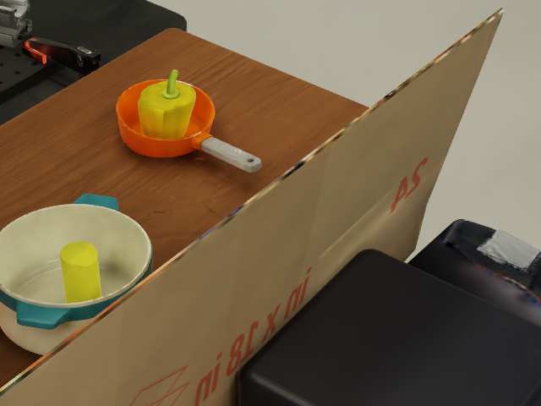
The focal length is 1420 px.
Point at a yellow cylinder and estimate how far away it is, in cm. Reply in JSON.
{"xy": [79, 281], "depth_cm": 104.2}
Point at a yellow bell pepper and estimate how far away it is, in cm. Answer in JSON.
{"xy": [168, 113], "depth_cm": 121.4}
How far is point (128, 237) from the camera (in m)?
1.091
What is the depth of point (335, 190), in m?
1.050
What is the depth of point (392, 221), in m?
1.230
